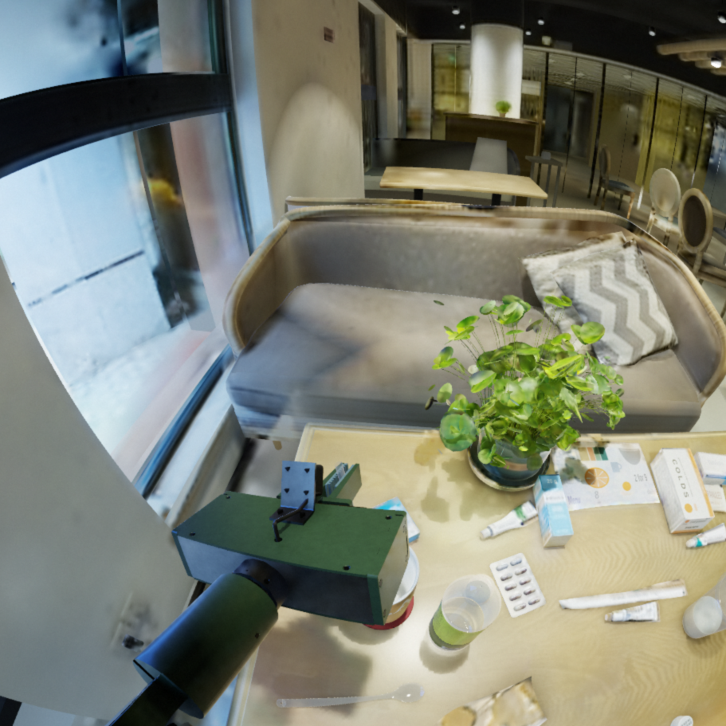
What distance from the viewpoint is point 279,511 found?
252 millimetres

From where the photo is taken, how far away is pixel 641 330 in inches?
43.44

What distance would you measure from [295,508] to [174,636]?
0.437 ft

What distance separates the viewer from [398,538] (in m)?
0.22

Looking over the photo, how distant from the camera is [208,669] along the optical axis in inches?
4.99

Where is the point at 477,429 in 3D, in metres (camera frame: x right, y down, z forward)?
(0.163, 0.095, 0.523)

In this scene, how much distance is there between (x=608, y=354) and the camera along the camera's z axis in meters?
1.13

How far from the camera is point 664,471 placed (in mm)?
529

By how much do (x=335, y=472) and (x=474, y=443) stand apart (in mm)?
401

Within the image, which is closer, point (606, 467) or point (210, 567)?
point (210, 567)

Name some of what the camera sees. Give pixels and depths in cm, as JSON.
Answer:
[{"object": "grey zigzag cushion", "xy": [609, 279], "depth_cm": 115.8}, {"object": "crumpled brown wrapper", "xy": [520, 715], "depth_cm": 29.8}, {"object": "green potted plant", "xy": [515, 450], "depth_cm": 52.5}, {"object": "water bottle", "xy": [461, 604], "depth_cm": 29.7}]

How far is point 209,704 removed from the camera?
117 millimetres

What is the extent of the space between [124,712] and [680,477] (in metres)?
0.78

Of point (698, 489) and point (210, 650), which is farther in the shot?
point (698, 489)

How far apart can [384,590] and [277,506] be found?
10.9 cm

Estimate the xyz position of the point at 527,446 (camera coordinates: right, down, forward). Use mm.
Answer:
(221, 113, 476)

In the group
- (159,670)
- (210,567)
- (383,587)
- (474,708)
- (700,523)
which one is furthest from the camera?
(700,523)

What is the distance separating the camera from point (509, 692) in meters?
0.32
